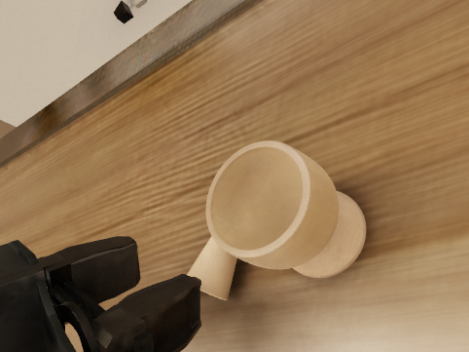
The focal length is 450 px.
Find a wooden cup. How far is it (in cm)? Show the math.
Pixel: (257, 208)
Endpoints: (215, 177), (360, 250)
Apparent size = √((360 - 215)² + (250 - 177)²) = 162 px
Physical size ≈ 7.1 cm
Depth = focal length · physical size / apparent size = 450 · 7.1 / 162 = 19.7 cm
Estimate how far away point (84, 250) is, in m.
0.213
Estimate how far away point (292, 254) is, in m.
0.166
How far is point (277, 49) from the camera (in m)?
0.267
